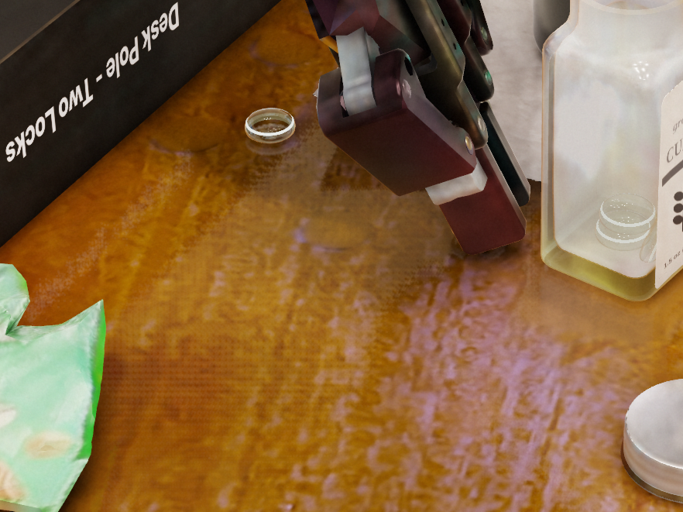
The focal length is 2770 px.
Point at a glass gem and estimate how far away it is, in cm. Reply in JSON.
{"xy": [272, 125], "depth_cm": 94.8}
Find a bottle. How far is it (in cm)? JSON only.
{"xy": [640, 91], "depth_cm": 82.3}
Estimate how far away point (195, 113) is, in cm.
96.9
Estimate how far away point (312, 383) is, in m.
0.845
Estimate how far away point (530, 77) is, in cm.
97.4
